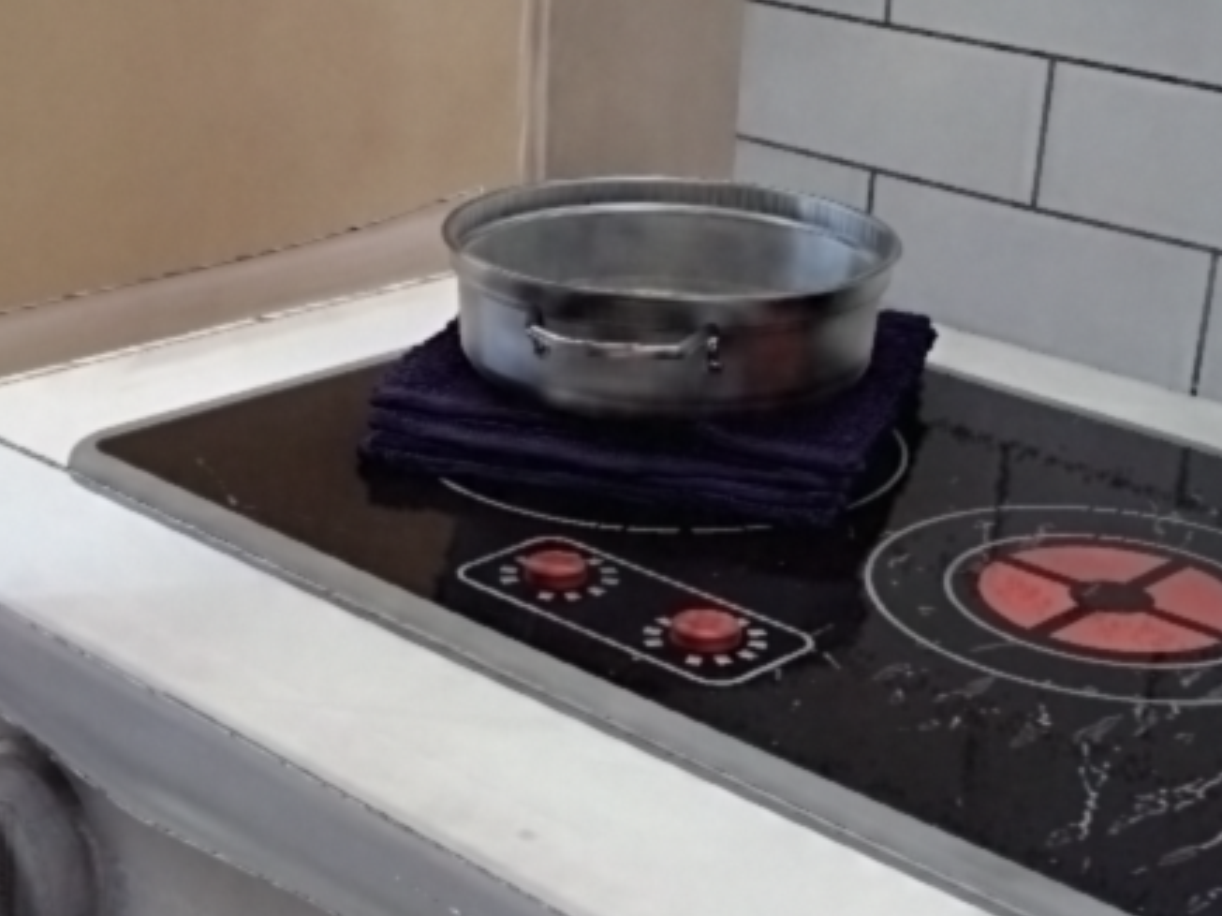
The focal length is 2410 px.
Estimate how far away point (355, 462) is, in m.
0.51
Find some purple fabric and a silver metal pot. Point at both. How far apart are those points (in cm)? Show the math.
Purple fabric: pixel (470, 428), depth ~ 50.1 cm
Silver metal pot: pixel (703, 327), depth ~ 47.4 cm
Offset in the image plane ~ 4.9 cm
Depth offset = 50.1 - 47.4 = 2.7 cm
Total distance = sqrt(offset in the image plane**2 + depth offset**2) = sqrt(4.9**2 + 2.7**2) = 5.6 cm
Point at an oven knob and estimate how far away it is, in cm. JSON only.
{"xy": [26, 835], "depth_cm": 45.9}
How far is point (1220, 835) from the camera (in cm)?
36.7
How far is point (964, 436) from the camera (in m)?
0.53
